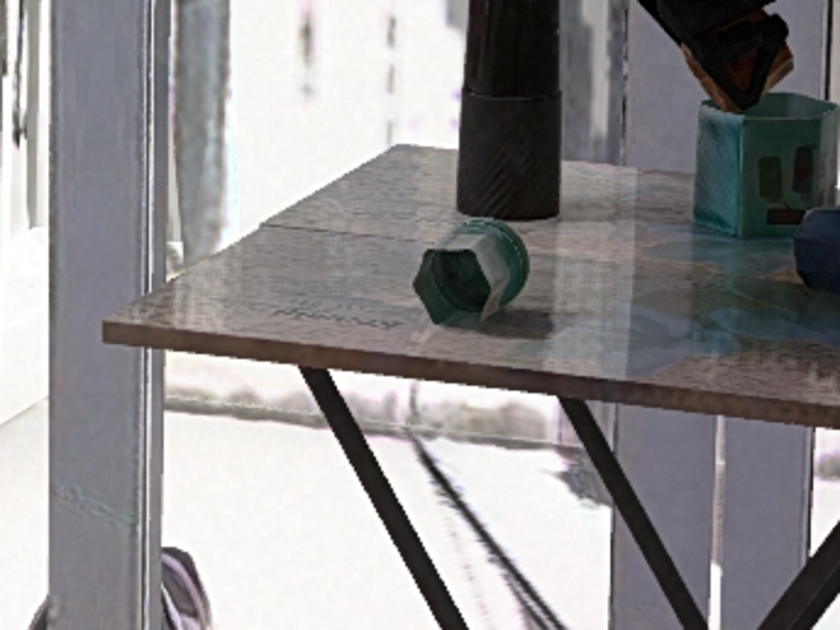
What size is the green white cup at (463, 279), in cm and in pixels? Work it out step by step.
True span ≈ 8.7 cm
Edges: (427, 311), (517, 233)
Apparent span = sqrt((517 - 427)^2 + (311 - 233)^2) = 119 px
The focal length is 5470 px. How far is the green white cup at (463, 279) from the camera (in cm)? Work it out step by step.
Depth = focal length * true span / apparent span = 5470 * 8.7 / 119 = 399.9 cm
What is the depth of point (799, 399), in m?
3.608
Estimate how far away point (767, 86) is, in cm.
387.9
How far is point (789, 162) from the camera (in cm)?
406.5
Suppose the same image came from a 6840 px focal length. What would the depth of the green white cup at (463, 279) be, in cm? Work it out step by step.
Depth = focal length * true span / apparent span = 6840 * 8.7 / 119 = 500.1 cm
